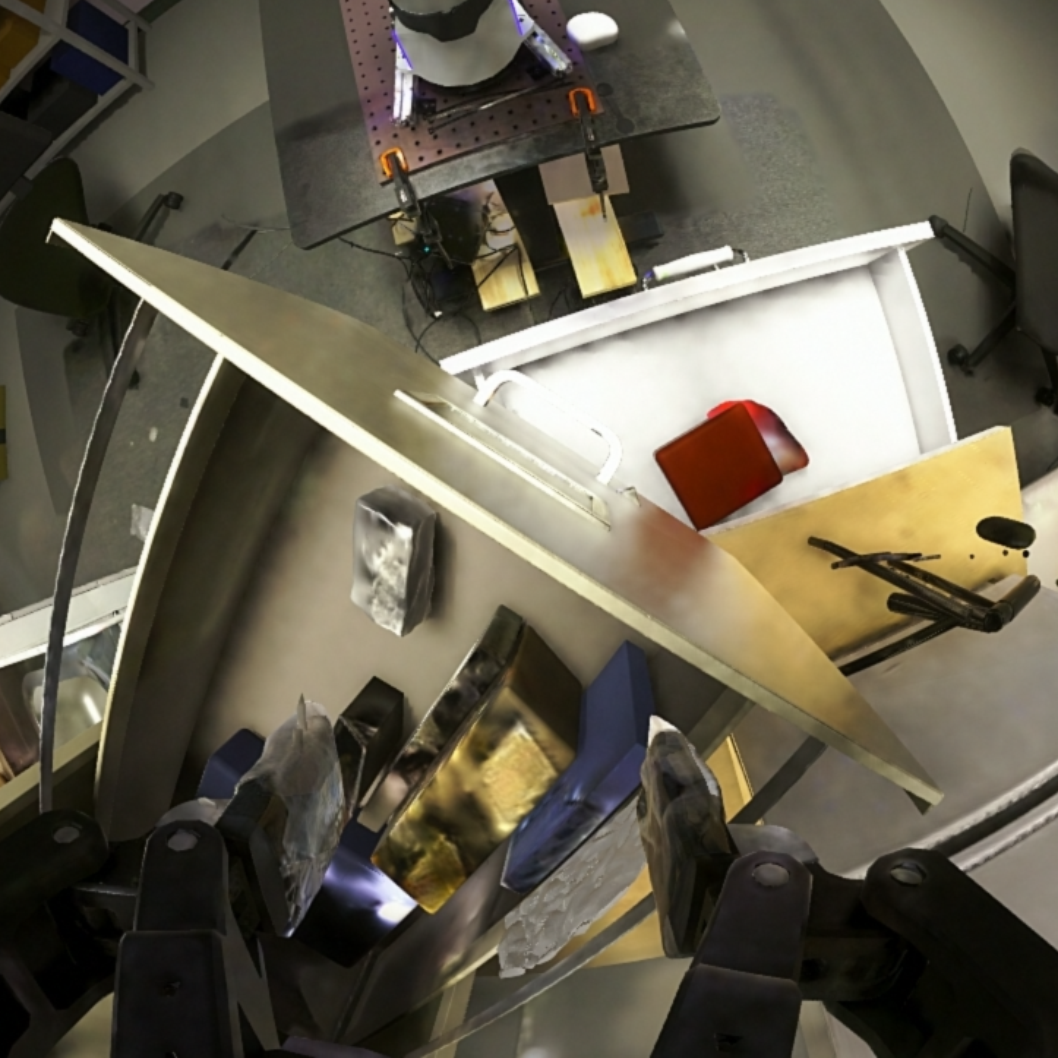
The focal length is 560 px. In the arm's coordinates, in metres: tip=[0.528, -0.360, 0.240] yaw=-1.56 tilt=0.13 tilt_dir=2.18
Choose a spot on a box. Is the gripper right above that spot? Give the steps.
Box: pixel (429, 730)
Going straight down, the gripper lands at: (569, 513)
Gap right in the image ≈ -0.095 m
Gap up in the image ≈ -0.147 m
Image right, in the arm's axes = (cos(yaw), sin(yaw)) = (cos(-1.56), sin(-1.56)) = (0.011, -1.000)
Image up, in the arm's axes = (-sin(yaw), cos(yaw)) = (1.000, 0.011)
Move = gap right × image right + gap up × image up = -0.095 × (0.011, -1.000) + (-0.147) × (1.000, 0.011) = (-0.148, 0.093) m
Goal = tip + move = (0.528, -0.360) + (-0.148, 0.093) = (0.380, -0.267) m
Length of the move = √((-0.148)² + 0.093²) = 0.175 m
Lined up (within 0.02 m)? 0.175 ≥ 0.02, so no
